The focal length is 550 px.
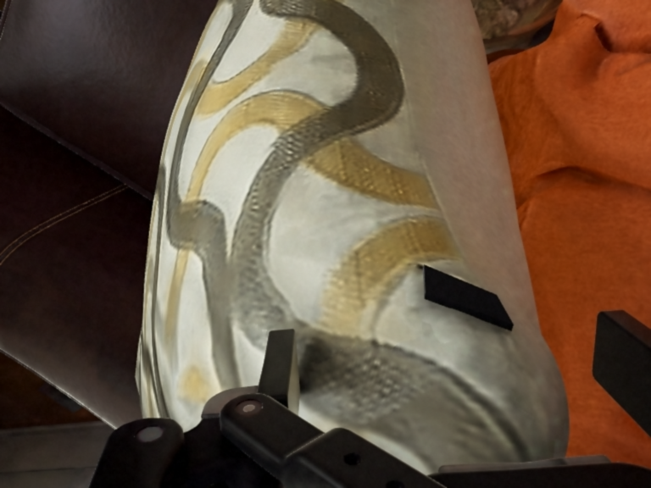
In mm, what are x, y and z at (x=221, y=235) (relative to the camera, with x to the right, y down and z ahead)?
(-39, -3, 209)

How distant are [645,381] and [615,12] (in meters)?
0.26

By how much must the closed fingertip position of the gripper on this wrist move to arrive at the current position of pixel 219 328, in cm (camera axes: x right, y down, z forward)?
(-7.2, 0.4, 2.8)

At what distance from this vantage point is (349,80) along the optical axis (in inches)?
9.18

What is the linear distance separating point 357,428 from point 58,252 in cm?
47.7

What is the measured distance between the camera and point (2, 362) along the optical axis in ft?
4.58

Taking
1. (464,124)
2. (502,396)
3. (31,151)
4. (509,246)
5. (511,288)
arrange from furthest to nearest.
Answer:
1. (31,151)
2. (464,124)
3. (509,246)
4. (511,288)
5. (502,396)

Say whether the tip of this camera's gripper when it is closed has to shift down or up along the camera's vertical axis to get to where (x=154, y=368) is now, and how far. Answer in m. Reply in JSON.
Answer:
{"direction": "down", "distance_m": 0.045}

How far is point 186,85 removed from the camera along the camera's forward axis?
1.115ft

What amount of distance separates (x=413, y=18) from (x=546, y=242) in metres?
0.14

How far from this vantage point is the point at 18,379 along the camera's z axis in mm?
1398

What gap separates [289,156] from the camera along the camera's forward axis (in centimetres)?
20.5

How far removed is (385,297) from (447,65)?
0.17m

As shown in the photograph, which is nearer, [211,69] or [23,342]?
[211,69]

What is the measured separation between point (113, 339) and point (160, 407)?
0.21 m

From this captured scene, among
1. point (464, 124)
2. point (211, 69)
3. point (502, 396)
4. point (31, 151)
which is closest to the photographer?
point (502, 396)

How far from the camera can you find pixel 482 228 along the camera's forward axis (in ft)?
0.61

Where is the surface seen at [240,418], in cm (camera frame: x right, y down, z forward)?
(-1.7, 3.4, 10.7)

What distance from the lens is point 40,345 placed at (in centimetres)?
51.9

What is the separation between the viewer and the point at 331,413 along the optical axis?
150mm

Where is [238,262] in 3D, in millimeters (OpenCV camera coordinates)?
(-31, 6, 194)

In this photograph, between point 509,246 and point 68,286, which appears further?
point 68,286

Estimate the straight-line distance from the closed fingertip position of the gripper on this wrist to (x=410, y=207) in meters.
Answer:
0.04

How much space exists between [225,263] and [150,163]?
0.50m

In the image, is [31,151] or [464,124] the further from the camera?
[31,151]

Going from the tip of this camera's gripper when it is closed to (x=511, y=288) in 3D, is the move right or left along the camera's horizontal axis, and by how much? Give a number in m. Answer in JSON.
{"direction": "right", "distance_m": 0.020}

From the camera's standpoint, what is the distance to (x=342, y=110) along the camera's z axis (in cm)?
21.6
